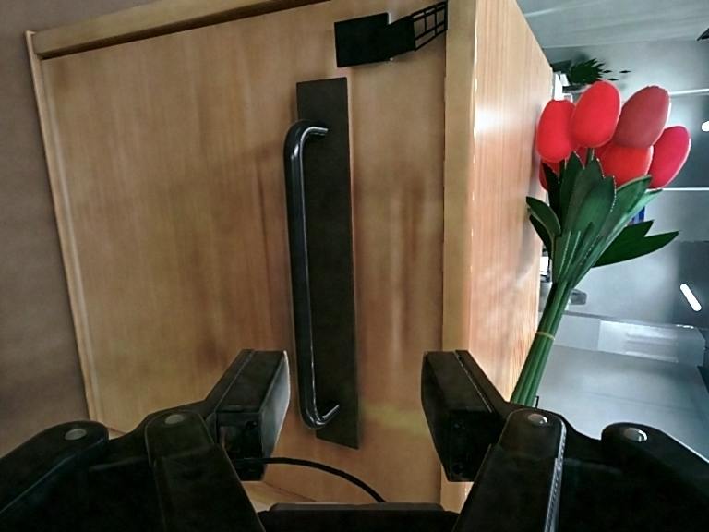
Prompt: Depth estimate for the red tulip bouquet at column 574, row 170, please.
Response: About 35.8 cm.

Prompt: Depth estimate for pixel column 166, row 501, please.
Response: About 6.8 cm.

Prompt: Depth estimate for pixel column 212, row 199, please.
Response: About 29.2 cm.

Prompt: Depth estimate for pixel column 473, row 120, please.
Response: About 20.5 cm.

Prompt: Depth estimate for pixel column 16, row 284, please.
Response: About 34.6 cm.

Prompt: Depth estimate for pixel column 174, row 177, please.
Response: About 30.3 cm.

